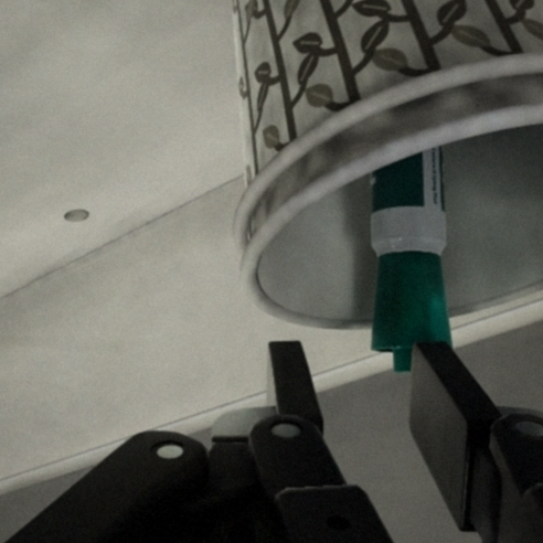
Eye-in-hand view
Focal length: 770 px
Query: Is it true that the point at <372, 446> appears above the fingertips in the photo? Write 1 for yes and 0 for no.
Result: 0
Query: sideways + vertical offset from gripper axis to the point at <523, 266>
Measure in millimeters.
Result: right by 45 millimetres, up by 19 millimetres
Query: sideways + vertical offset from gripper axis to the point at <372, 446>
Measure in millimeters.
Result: right by 31 millimetres, down by 82 millimetres
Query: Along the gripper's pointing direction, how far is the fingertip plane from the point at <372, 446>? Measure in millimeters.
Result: about 114 millimetres
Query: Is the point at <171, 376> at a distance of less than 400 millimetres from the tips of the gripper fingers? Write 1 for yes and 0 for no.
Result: 1
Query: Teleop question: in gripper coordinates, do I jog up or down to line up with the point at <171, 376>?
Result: down
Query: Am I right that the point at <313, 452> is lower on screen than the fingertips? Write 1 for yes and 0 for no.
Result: 1
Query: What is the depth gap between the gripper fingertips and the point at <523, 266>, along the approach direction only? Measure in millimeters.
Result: about 25 millimetres
